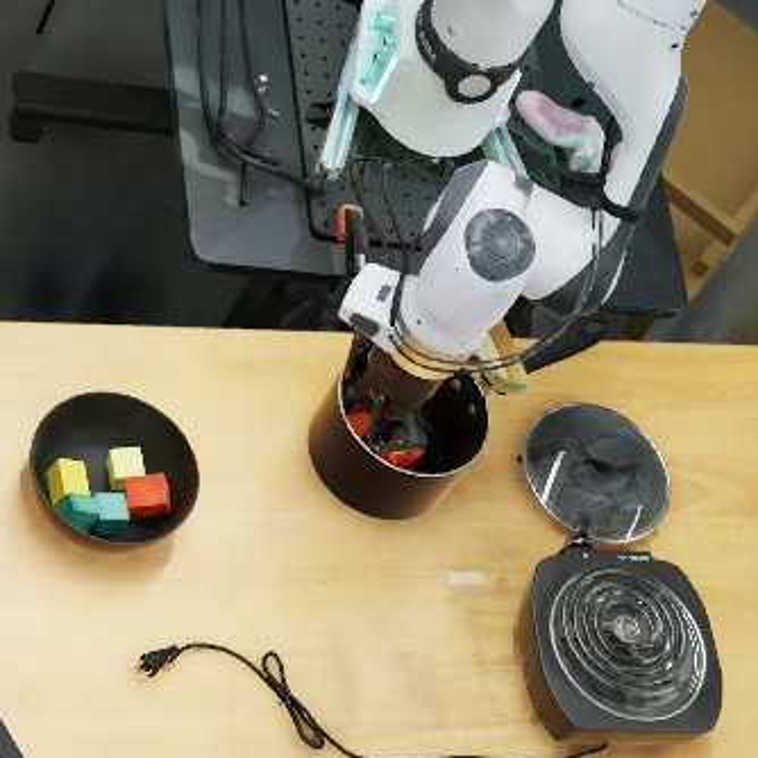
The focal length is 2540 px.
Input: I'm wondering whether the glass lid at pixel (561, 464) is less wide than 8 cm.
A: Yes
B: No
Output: B
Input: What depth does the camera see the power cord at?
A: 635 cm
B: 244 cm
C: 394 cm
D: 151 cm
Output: B
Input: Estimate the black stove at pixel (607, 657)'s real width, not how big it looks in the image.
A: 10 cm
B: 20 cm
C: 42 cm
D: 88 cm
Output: B
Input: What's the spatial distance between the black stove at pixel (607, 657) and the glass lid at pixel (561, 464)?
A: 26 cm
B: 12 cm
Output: A
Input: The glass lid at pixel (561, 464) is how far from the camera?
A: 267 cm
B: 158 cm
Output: A
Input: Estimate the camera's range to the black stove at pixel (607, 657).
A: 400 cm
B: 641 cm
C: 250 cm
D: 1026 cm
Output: C
